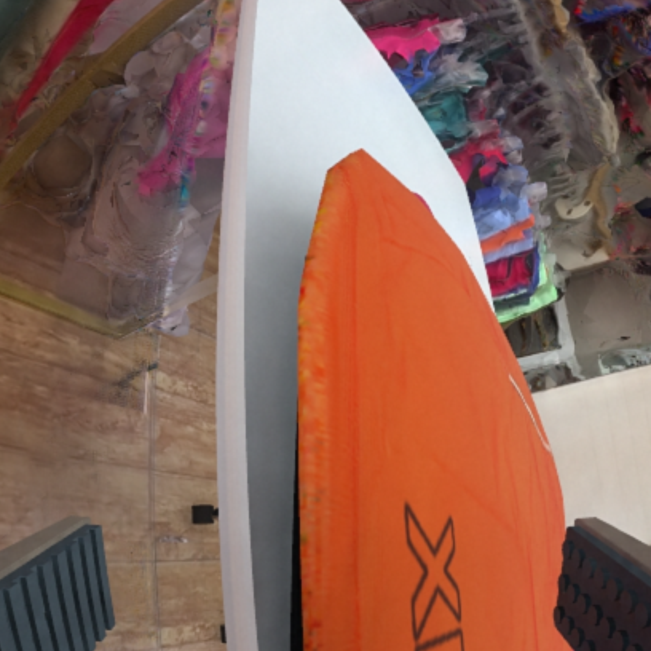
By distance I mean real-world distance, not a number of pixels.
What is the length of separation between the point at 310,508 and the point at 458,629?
0.262 feet

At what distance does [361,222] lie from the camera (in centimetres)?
15.1

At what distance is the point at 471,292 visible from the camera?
0.838ft

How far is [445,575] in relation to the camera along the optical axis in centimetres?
13.2

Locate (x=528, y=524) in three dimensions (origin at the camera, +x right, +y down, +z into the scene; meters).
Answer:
(0.113, 0.106, 0.249)

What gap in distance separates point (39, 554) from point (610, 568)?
0.264 ft

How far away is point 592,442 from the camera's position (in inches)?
40.41

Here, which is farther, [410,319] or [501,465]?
[501,465]

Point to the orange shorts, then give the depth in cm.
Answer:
[447, 631], 12.2 cm

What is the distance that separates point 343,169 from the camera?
6.08 inches

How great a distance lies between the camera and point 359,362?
0.123 m

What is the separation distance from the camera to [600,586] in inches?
2.20

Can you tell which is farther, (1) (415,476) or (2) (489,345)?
(2) (489,345)

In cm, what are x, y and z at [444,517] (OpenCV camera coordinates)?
(3.6, 5.7, 14.2)

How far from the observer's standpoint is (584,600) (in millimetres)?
60

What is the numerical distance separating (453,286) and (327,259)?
0.379 feet

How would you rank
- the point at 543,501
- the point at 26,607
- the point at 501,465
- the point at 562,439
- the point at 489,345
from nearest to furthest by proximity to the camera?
the point at 26,607
the point at 501,465
the point at 489,345
the point at 543,501
the point at 562,439

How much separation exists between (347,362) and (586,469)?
1.135m
